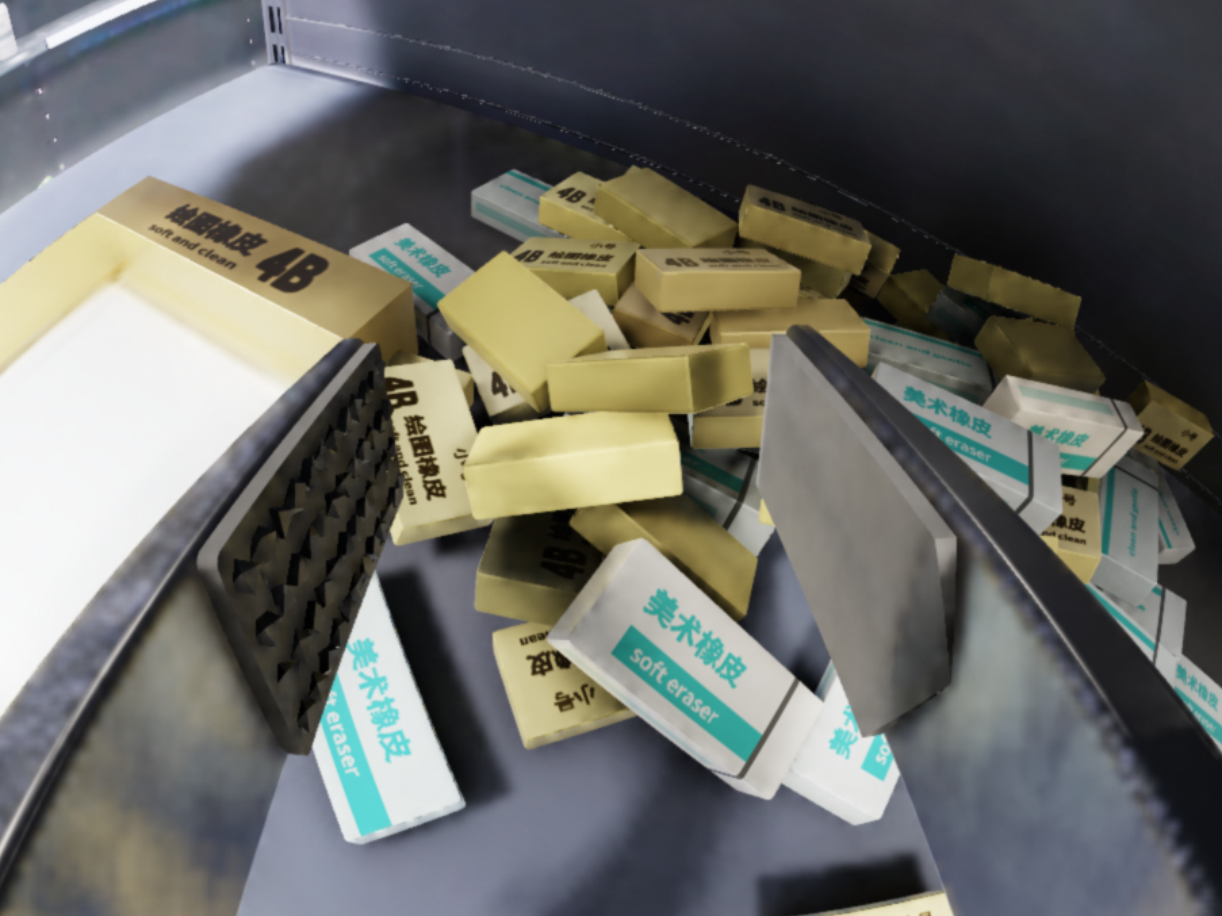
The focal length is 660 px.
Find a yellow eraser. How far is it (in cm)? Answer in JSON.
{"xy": [523, 460], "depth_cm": 10.9}
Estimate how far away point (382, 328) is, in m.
0.149
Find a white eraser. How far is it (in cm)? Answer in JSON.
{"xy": [720, 688], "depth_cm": 10.7}
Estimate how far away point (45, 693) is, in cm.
2.9
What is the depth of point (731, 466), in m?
0.144
